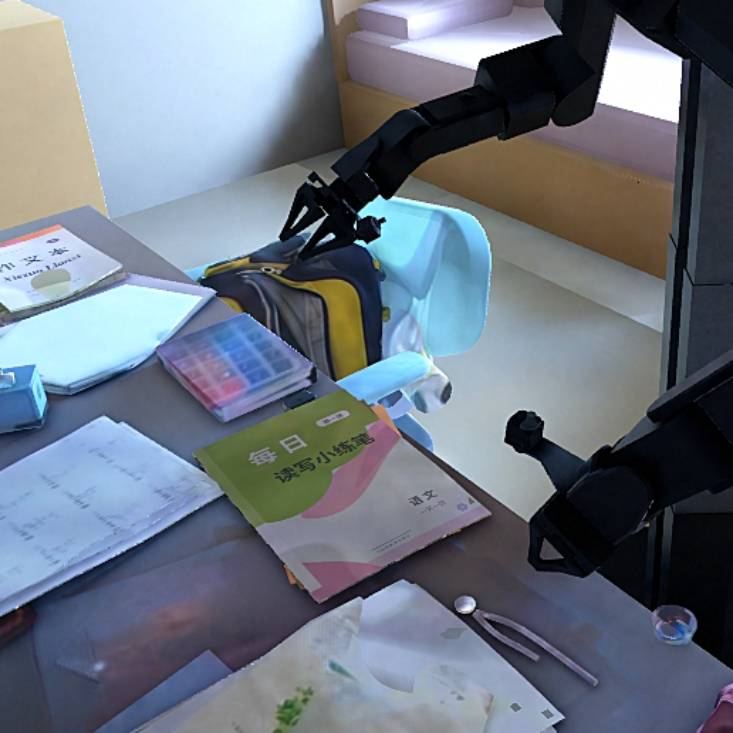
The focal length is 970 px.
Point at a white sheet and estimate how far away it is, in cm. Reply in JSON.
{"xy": [415, 617], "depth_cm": 87.8}
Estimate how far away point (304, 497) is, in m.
1.04
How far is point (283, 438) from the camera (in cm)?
114.1
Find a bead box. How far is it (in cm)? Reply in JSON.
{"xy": [227, 377], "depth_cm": 125.3}
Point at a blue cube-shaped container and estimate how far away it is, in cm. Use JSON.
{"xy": [20, 389], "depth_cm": 119.0}
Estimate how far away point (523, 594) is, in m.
0.92
